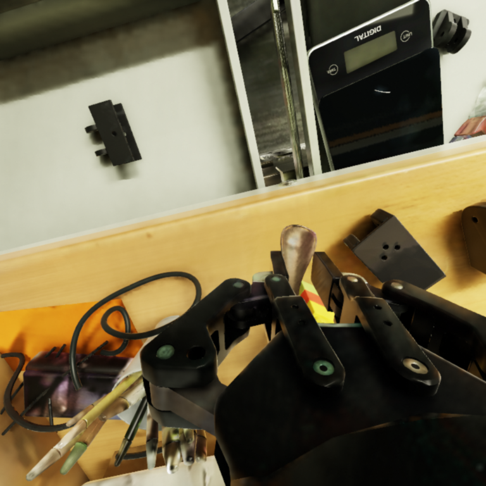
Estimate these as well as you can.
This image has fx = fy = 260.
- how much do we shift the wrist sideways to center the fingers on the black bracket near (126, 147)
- Left 192 millimeters
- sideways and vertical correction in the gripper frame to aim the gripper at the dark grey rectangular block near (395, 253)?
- Right 95 millimeters / down 13 millimeters
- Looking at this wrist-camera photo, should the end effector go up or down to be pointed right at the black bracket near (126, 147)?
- Up
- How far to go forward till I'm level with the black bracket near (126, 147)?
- About 210 millimeters
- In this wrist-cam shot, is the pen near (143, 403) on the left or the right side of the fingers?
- Left
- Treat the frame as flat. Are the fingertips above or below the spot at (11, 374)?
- Above
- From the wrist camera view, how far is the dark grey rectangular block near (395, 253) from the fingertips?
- About 108 millimeters
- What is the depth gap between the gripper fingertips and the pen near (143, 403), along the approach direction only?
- About 16 millimeters
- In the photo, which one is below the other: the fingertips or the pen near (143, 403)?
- The pen near (143, 403)
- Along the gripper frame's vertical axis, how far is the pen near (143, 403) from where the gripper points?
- Down 151 millimeters
